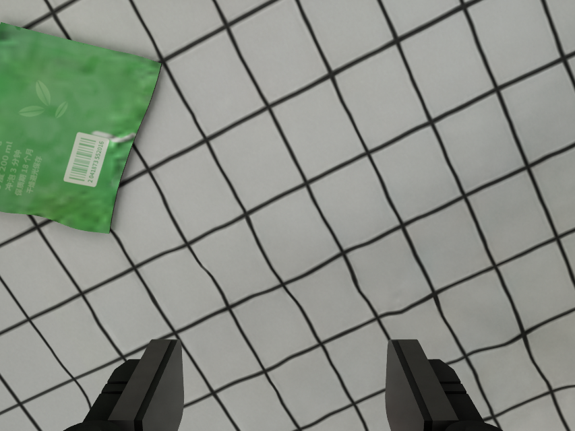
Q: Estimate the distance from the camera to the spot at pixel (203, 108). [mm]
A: Around 306 mm.
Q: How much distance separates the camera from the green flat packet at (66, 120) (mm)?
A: 303 mm or so.
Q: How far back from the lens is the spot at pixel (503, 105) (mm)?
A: 305 mm or so.
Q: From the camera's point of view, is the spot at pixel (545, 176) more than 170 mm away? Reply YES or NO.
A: YES
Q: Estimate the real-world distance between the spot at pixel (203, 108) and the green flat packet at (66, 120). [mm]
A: Around 73 mm, point to point.
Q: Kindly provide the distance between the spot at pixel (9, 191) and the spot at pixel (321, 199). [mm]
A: I'd say 173 mm.
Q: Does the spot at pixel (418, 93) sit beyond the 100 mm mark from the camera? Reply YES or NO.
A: YES
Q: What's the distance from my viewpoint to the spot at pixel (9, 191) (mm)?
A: 315 mm.
